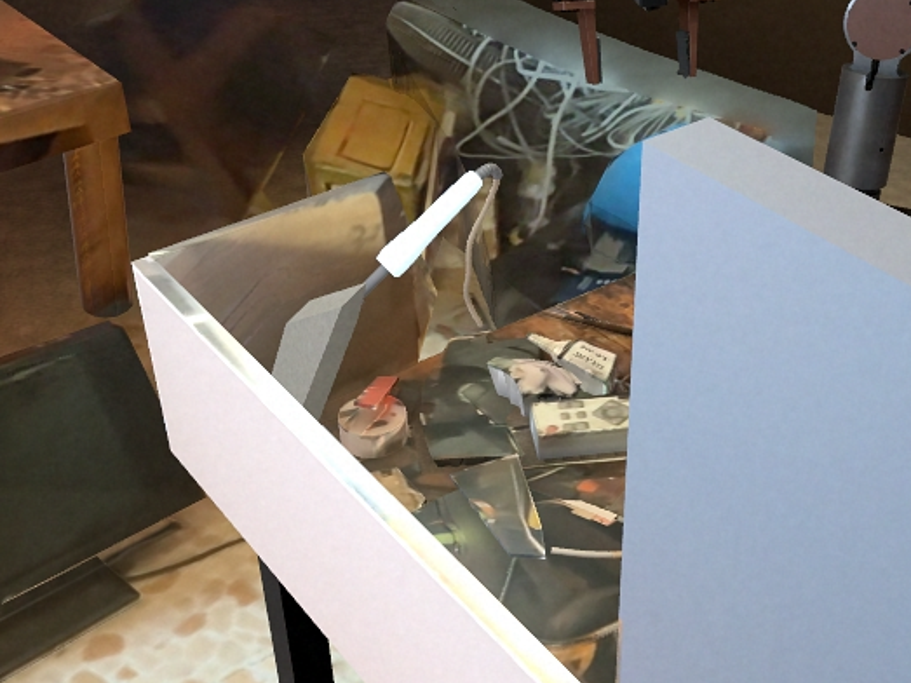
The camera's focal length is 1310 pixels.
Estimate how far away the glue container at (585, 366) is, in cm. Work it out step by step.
Physical size: about 6.4 cm
Edge pixels: (543, 348), (614, 378)
Size in the image = sqrt((614 - 543)^2 + (378 - 348)^2) = 77 px
Depth = focal length * physical size / size in the image = 1310 * 6.4 / 77 = 108.9 cm
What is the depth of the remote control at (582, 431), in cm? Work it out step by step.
Physical size: about 4.6 cm
Edge pixels: (579, 397), (585, 454)
Size in the image = sqrt((585 - 579)^2 + (454 - 397)^2) = 57 px
Depth = focal length * physical size / size in the image = 1310 * 4.6 / 57 = 105.7 cm
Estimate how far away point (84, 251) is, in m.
1.60
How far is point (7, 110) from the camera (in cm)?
141.8
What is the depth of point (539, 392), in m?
1.01
